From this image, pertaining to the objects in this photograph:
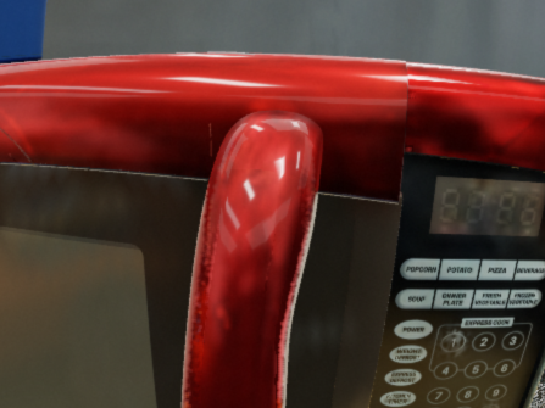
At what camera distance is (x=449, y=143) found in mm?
175

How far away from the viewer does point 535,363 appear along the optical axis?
0.209 m

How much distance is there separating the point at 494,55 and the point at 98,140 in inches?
43.28

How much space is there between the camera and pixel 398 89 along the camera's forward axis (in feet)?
0.352

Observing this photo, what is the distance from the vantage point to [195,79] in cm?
11.6

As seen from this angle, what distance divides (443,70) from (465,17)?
0.924 meters

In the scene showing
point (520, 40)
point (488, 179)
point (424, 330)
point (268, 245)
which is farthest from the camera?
point (520, 40)

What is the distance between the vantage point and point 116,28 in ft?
2.256

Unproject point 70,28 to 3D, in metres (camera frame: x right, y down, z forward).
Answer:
(-0.301, -0.268, 0.659)

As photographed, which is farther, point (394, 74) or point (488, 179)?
point (488, 179)

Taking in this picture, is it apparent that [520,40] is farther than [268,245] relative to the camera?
Yes

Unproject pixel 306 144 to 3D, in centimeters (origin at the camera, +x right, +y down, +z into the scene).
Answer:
(0.7, -1.3, 10.2)

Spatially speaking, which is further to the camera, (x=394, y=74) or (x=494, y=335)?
(x=494, y=335)

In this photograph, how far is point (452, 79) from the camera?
0.171 m

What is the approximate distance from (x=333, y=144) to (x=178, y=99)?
0.129 feet

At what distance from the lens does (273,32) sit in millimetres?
792

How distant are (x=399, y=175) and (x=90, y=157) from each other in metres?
0.080

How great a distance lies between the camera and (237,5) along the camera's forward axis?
754 millimetres

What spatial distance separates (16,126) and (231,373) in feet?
0.311

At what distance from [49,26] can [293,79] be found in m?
0.674

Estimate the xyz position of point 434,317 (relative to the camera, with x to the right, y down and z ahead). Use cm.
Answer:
(7.1, 4.9, 20.2)

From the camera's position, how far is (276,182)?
95mm

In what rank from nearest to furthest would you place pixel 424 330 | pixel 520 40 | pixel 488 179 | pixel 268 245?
pixel 268 245 → pixel 488 179 → pixel 424 330 → pixel 520 40
